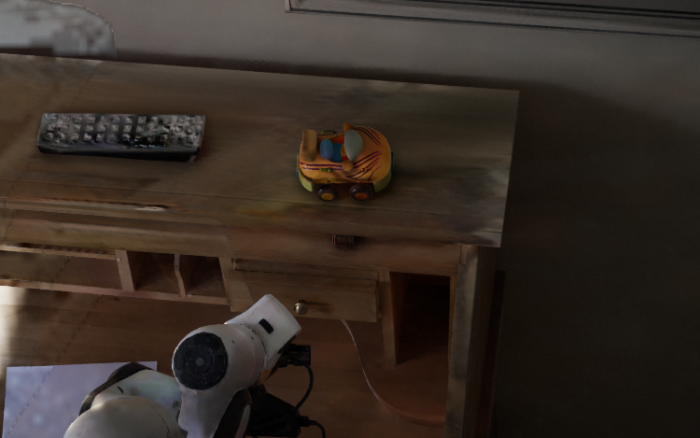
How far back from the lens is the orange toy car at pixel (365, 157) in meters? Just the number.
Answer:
3.24
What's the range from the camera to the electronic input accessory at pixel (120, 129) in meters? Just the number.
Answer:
3.33
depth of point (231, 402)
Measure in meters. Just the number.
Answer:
3.11
